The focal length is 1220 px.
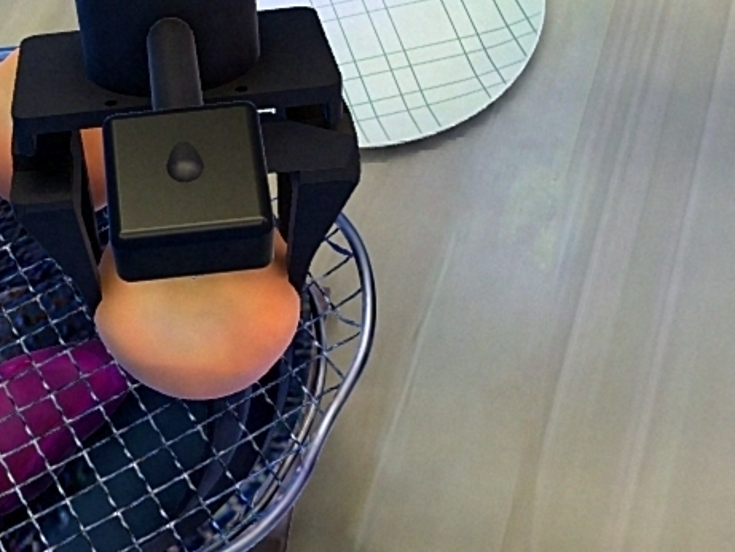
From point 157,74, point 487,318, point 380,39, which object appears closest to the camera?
point 157,74

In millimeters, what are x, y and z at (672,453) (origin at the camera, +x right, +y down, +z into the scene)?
(153, 91, 662)

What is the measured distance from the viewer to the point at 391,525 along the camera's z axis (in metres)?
0.628

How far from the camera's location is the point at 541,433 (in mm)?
661

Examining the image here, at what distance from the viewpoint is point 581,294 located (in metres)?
0.705

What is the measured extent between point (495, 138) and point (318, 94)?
39.3 centimetres

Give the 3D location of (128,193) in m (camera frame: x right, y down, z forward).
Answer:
(-0.060, -0.021, 0.305)

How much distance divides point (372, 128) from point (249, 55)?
1.195 ft

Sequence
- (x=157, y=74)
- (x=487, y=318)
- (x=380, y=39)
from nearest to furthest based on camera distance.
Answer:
(x=157, y=74), (x=487, y=318), (x=380, y=39)

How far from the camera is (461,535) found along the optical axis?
2.065ft

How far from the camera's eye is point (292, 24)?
1.349 feet

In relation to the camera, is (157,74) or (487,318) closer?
(157,74)

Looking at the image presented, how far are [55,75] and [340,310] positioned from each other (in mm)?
327

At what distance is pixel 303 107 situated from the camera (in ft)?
1.343

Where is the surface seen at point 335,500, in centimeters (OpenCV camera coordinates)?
(-1.7, 11.5, 63.2)

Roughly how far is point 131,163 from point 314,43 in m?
0.108

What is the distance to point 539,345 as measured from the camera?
0.687 m

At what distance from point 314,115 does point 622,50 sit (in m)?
0.436

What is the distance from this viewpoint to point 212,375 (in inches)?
16.57

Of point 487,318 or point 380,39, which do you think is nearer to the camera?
point 487,318

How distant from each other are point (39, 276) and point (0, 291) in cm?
2.1

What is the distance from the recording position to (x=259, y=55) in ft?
1.284
